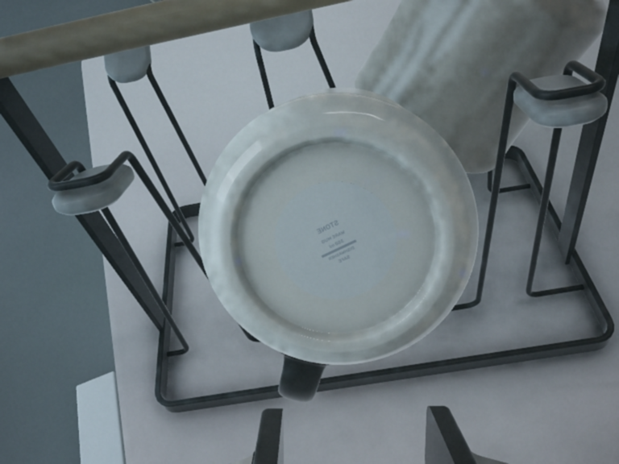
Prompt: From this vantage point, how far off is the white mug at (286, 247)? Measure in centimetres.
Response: approx. 17.2 cm

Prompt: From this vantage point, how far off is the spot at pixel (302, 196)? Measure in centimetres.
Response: approx. 16.8 cm

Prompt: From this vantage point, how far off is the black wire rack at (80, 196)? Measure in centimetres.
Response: approx. 17.9 cm

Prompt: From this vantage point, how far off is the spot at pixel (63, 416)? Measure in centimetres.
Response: approx. 112.7 cm

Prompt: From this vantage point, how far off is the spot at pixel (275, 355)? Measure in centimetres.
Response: approx. 30.8 cm

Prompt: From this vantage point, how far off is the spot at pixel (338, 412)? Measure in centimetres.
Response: approx. 28.2 cm

